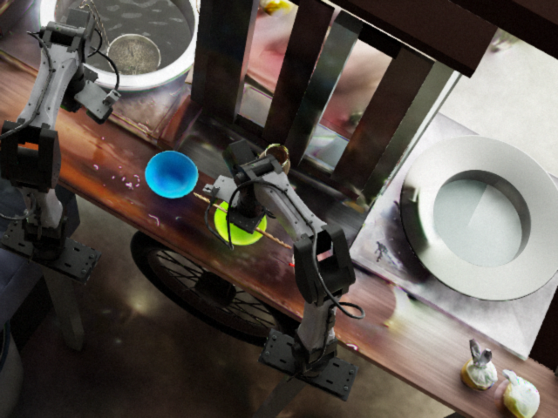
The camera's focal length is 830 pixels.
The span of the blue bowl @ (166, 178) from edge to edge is 0.4 feet.
